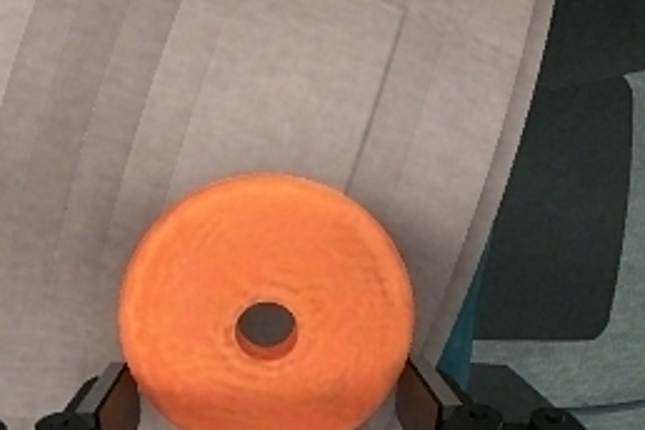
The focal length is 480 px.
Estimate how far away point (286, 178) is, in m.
0.124
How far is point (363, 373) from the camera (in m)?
0.135
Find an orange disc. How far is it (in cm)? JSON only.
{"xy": [263, 246], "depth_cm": 12.7}
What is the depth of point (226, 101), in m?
0.162
